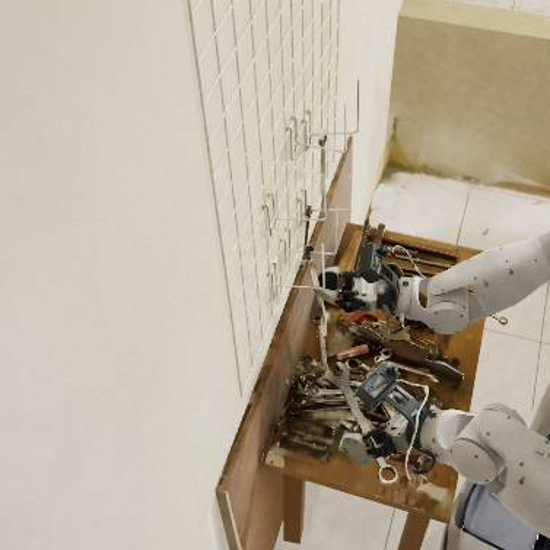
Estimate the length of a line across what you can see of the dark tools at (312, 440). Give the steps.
Real span ~ 10.2 cm
Endpoints: (280, 435), (332, 444)
Span in pixels = sqrt((332 - 280)**2 + (444 - 435)**2) = 53 px
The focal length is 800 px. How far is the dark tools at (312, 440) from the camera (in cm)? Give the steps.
Distance from the camera = focal length * real span / span in pixels = 800 * 10.2 / 53 = 154.0 cm
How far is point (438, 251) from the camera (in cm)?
185.5
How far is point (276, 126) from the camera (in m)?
1.21
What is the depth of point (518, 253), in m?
1.42
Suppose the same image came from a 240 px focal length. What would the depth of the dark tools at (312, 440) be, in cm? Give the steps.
Distance from the camera = focal length * real span / span in pixels = 240 * 10.2 / 53 = 46.2 cm
